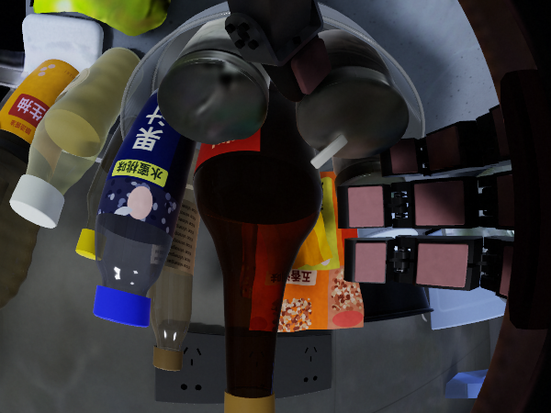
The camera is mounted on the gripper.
How far away does point 376,234 sit from the point where this was shot?
A: 27 inches
B: 13 inches
C: 7 inches
D: 53 inches
B
Distance of the small juice bottle at 90,118 relative to the blue cap juice bottle at 134,204?
A: 2 inches
B: 3 inches
B
Give me the depth of the white rounded-square slab at 77,50.
A: 3 inches
B: 11 inches
C: 6 inches
C
Length of the straight line joining the white rounded-square slab at 77,50 and point 343,124?
A: 17 inches
B: 3 inches
C: 10 inches
D: 6 inches
C
What's the depth to the small juice bottle at 90,118?
A: 2 inches
B: 3 inches
C: 5 inches
D: 7 inches
C
Find which of point 182,174 and point 366,58 lies farther from the camera.
A: point 182,174
B: point 366,58
A
